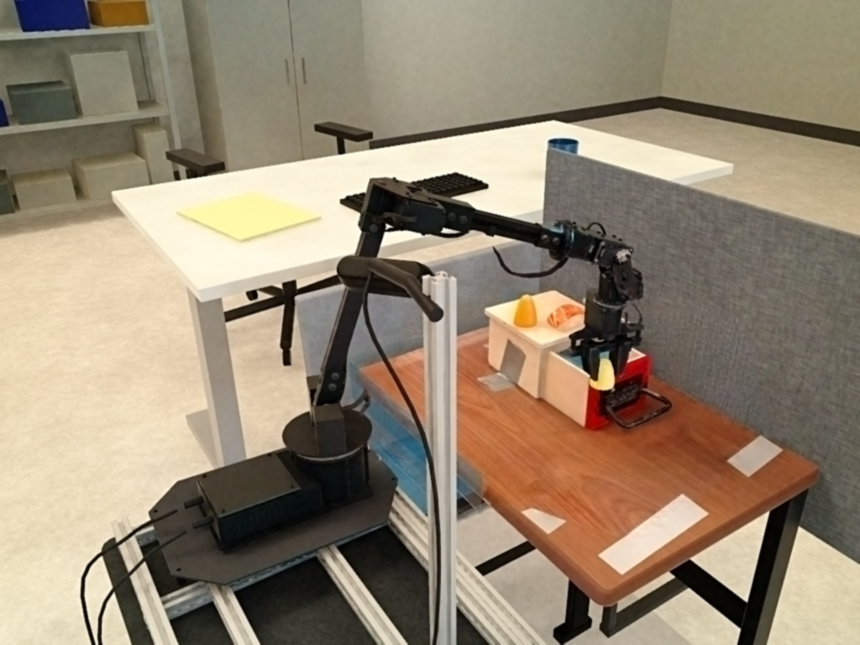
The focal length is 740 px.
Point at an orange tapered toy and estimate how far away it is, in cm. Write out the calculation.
Pixel: (526, 317)
Edge pixels: (525, 294), (525, 327)
Apparent size = 327 - 294 = 33 px
Real size ≈ 4.9 cm
Depth = focal length * real size / apparent size = 740 * 4.9 / 33 = 109.9 cm
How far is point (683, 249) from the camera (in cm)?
107.9
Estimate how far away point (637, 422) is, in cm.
100.2
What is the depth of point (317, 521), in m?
0.85
